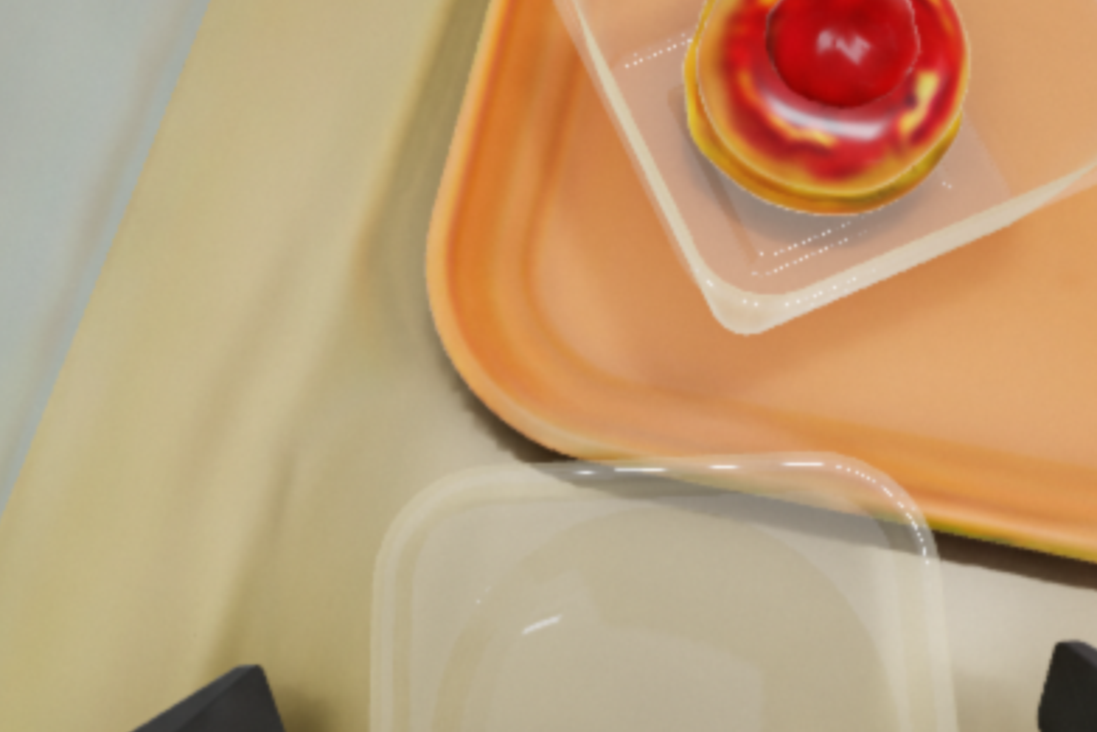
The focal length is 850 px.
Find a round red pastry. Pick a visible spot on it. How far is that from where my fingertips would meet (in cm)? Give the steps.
Where the fingertips would meet: at (656, 691), depth ≈ 10.9 cm
Round red pastry: at (879, 46), depth ≈ 12.0 cm
Ahead = object depth − fingertip depth = 12.0 − 10.9 = 1.1 cm
Right of the fingertips ≈ 3.2 cm
Down from the fingertips ≈ -8.8 cm
Straight-line distance = √(ahead² + right² + down²) = √(1.1² + 3.2² + (-8.8)²) = 9.4 cm
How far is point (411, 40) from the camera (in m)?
0.15
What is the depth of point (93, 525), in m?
0.14
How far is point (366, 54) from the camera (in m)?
0.15
